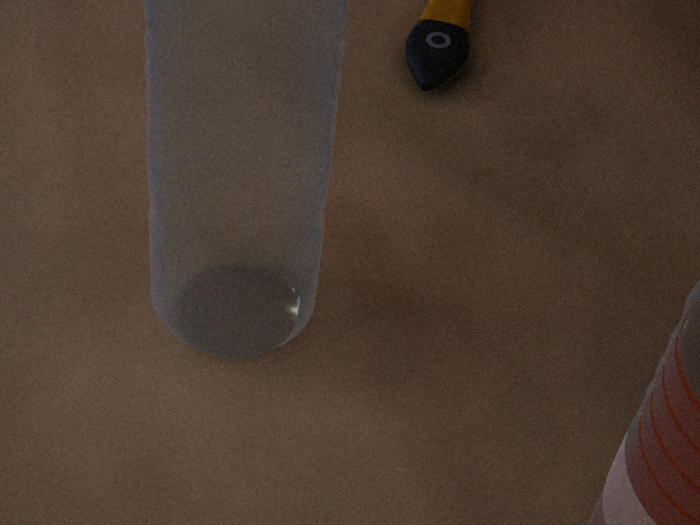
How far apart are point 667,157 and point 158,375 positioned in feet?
0.740

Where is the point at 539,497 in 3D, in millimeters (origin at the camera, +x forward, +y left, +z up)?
(389, -58, -72)

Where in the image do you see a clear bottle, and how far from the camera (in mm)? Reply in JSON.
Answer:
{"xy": [273, 127], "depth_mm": 336}

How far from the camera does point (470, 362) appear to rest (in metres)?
0.423

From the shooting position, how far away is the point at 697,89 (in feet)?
1.759

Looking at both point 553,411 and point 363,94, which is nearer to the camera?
point 553,411

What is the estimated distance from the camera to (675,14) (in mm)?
572

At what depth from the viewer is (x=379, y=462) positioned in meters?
0.392

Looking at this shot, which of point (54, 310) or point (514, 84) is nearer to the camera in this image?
point (54, 310)

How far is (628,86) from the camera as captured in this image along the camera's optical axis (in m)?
0.533

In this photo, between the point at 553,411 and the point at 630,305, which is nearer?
the point at 553,411

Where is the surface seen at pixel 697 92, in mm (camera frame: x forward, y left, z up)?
(535, -146, 72)

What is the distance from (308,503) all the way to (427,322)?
0.275 feet

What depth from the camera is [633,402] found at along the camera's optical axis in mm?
418

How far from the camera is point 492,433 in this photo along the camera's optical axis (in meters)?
0.404

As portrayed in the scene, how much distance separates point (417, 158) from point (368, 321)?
0.087 m

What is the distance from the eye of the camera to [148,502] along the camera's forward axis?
374 millimetres

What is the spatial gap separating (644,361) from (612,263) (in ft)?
0.148
